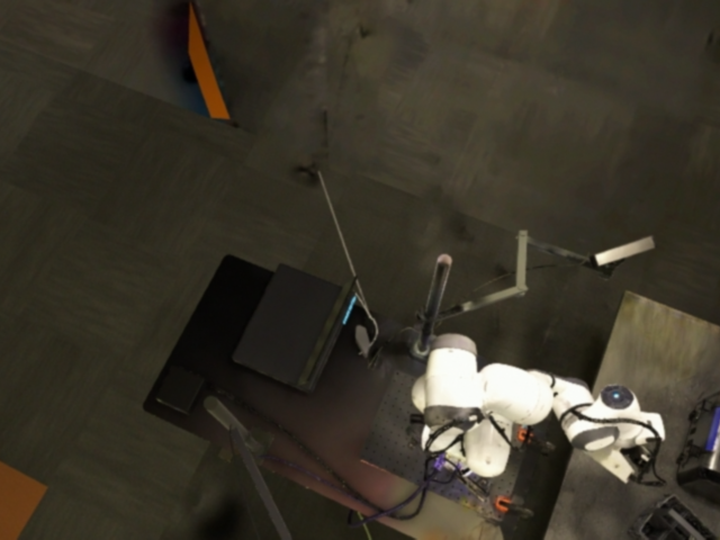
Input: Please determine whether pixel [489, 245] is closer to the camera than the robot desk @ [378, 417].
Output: No.
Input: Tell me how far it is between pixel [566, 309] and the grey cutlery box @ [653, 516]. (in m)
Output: 1.45
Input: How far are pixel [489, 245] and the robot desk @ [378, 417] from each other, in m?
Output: 1.55
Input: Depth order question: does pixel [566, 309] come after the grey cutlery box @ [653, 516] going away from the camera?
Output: Yes.
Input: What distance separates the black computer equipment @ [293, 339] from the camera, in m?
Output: 2.17
